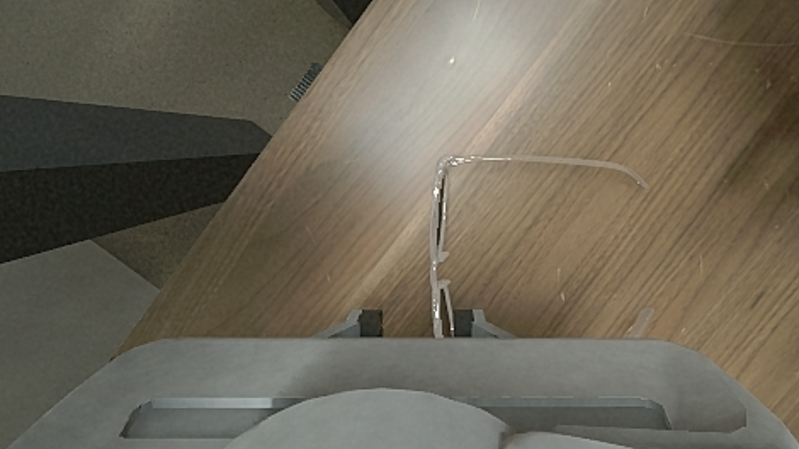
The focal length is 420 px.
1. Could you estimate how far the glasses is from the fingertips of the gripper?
about 1.7 in
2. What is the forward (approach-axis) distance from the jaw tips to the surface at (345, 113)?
about 3.3 in
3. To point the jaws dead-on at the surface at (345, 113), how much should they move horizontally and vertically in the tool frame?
left by 2.1 in, up by 4.2 in
